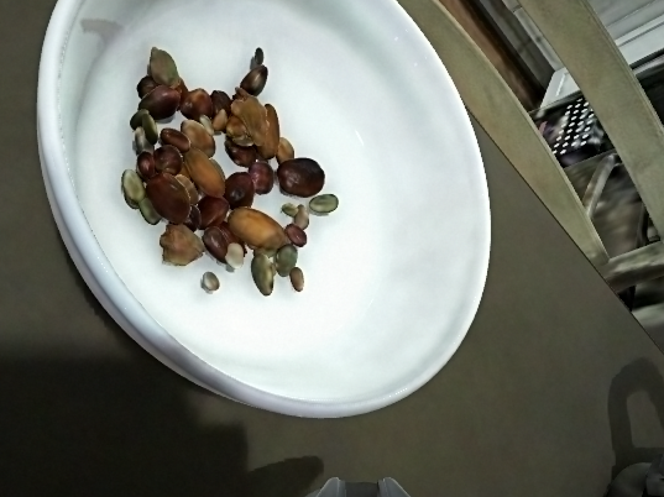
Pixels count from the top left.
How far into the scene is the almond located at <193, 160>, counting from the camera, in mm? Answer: 207 millimeters or so.
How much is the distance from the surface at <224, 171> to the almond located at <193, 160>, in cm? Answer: Around 1.7 centimeters, point to point.
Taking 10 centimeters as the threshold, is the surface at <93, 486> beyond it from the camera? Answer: Yes
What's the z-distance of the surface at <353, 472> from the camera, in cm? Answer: Somewhere near 24.7 centimeters.
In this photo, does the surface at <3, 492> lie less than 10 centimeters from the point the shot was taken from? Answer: No
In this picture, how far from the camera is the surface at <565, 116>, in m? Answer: The surface at <565, 116> sits about 1.725 meters away.
